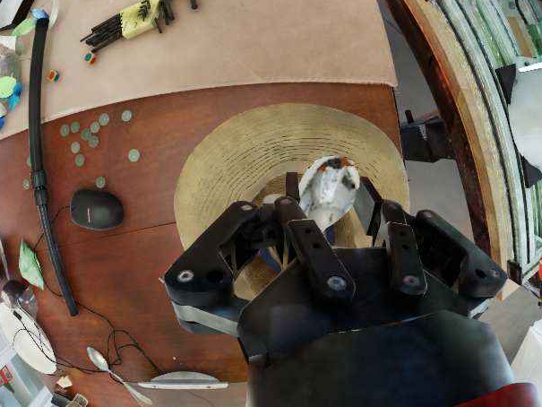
1. For this image, is the black computer mouse at <88, 210> less than 80 cm away from the camera?
Yep
2. dist the long black stick at <43, 200> to the black computer mouse at <88, 210> (centimeters)?
~11.2 cm
3. How much is the distance from the point at <70, 375> to the point at <76, 25> (centimeters)?
~78.6 cm
4. Give the depth of the point at <109, 97> relative to the camera. (in centimeters)
~34.5 cm
